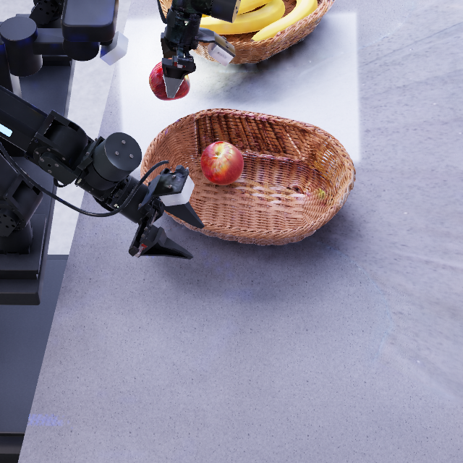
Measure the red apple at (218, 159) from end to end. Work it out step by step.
Physical size ≈ 7.8 cm
Edge pixels: (206, 147), (237, 178)
Size in pixels = √((237 - 206)² + (178 - 147)²) = 44 px
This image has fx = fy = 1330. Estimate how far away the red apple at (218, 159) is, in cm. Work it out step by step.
Depth = focal length · physical size / size in pixels = 1330 · 7.8 / 44 = 235.8 cm
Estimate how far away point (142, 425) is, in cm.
206.6
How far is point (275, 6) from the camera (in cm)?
264.2
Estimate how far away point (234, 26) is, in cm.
261.8
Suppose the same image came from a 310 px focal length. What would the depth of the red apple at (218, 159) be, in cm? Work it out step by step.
Depth = focal length · physical size / size in pixels = 310 · 7.8 / 44 = 55.0 cm
